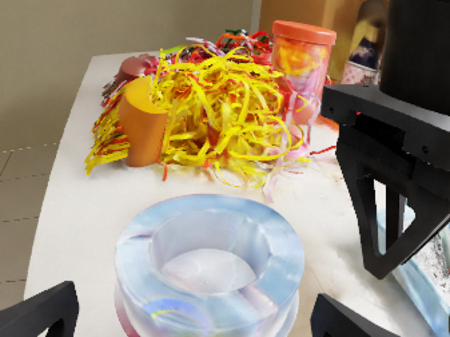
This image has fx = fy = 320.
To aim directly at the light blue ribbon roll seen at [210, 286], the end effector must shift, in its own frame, down.
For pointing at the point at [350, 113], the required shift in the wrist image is up.
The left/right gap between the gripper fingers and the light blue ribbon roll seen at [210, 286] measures 0.5 centimeters to the right.
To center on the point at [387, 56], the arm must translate right.
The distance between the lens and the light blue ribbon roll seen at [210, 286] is 14.9 centimeters.
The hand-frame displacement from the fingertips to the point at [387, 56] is 8.4 centimeters to the right, 9.0 centimeters up and 4.7 centimeters forward.
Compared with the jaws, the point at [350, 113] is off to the right.
